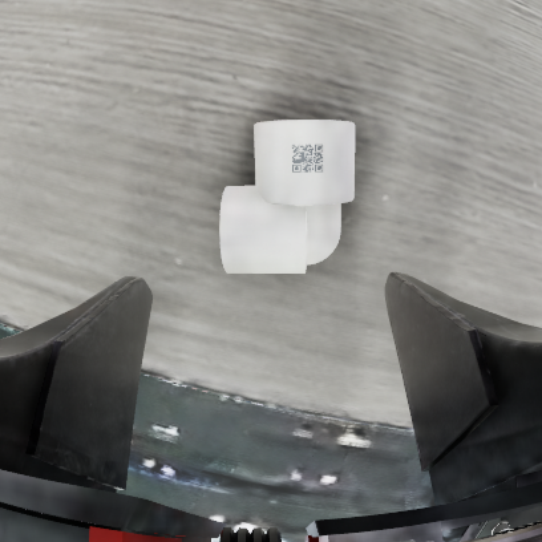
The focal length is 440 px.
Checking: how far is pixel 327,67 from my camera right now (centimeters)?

Looks like 17.0 cm.

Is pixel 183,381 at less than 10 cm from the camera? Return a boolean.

false

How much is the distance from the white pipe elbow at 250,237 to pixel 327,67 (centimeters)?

Just about 8.1 cm.

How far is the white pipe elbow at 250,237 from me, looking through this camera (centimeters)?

About 15.3 cm from the camera.

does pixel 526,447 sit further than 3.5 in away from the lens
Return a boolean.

false

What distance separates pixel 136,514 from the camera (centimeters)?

Close to 3.0 cm.

